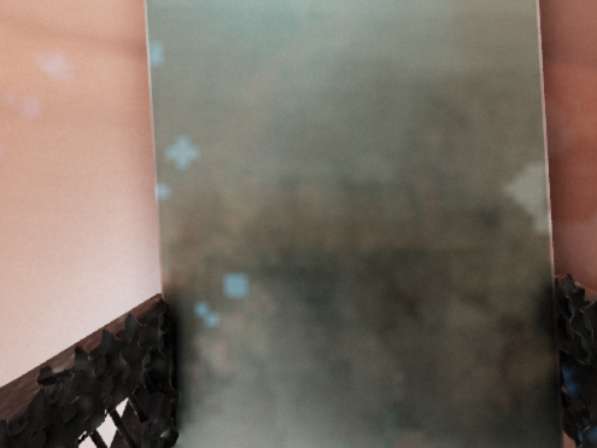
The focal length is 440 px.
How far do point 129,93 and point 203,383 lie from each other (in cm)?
7.1

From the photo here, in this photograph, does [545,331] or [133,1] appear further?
[133,1]

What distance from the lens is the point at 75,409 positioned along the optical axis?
0.066 m

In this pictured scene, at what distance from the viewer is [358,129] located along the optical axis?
0.085 m

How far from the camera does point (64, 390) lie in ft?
0.211

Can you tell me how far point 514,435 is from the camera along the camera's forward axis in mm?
84

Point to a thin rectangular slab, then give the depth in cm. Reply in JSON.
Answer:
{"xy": [378, 423], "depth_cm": 8.8}

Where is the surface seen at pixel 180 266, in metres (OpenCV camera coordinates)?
(-0.023, 0.008, 0.092)

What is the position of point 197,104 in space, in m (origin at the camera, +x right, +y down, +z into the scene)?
(-0.020, -0.024, 0.090)

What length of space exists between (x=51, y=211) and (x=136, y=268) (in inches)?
1.05

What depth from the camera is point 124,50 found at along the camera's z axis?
0.112 m

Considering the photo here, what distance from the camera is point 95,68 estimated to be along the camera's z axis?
113mm

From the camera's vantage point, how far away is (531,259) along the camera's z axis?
3.23 inches

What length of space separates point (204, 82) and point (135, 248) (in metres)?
0.048

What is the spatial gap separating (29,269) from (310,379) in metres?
0.080

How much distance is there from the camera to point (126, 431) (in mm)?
80
